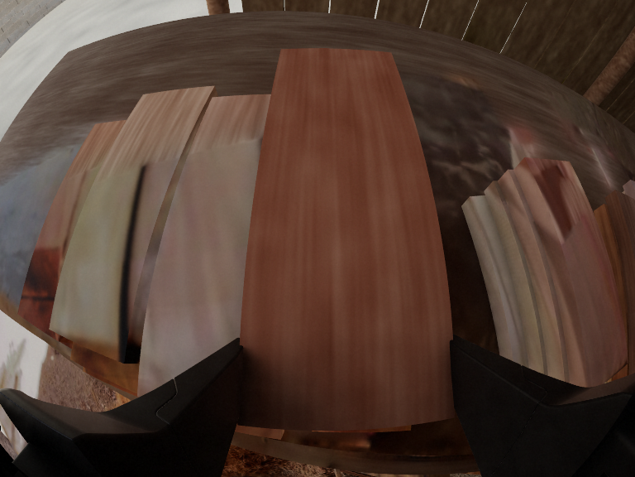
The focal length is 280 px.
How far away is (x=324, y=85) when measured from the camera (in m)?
0.134

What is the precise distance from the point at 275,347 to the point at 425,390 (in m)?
0.051

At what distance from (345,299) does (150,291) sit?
0.101 meters

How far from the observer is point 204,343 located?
116 millimetres

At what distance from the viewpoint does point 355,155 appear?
0.114 metres

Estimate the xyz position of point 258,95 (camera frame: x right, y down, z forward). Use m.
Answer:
(-0.042, -0.101, 0.177)

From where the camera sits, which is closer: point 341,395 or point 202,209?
point 341,395

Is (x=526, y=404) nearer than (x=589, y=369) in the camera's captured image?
Yes

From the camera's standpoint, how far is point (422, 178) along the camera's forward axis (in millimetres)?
109

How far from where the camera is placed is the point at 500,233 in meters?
0.219

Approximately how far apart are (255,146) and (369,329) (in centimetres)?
12.3

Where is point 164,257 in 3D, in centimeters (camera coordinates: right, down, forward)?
(-8.0, 1.0, 13.1)

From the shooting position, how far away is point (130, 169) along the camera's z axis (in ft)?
0.508

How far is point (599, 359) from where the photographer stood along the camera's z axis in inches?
4.67

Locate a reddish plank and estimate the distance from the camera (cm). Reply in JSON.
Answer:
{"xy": [337, 167], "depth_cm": 11.1}

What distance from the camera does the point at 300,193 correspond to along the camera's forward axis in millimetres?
106

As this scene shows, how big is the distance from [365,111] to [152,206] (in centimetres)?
12.9

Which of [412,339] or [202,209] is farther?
[202,209]
